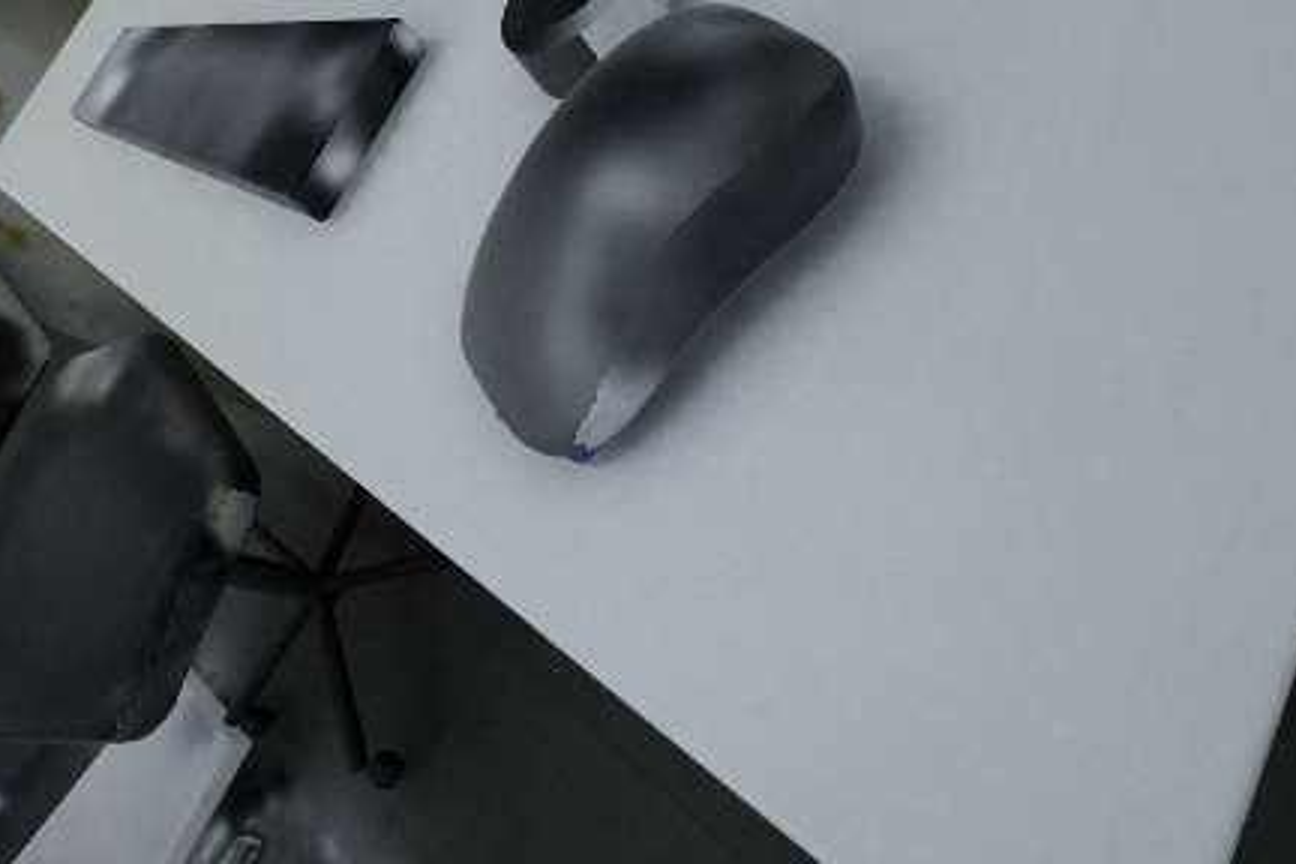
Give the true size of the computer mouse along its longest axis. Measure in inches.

Approximately 3.9 in.

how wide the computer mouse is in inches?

Approximately 2.2 in.

